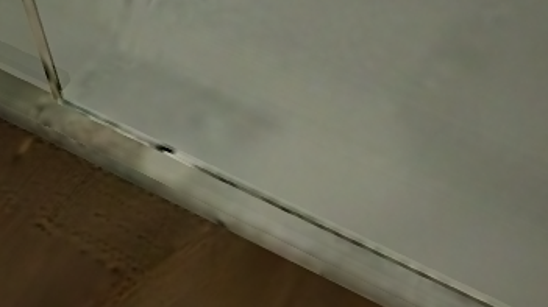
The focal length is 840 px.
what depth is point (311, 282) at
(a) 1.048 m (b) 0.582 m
(b)
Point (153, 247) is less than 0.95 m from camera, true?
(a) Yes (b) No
(a)
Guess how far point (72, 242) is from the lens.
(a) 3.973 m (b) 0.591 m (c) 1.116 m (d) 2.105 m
(b)
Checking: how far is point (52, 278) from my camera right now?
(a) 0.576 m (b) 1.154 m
(a)
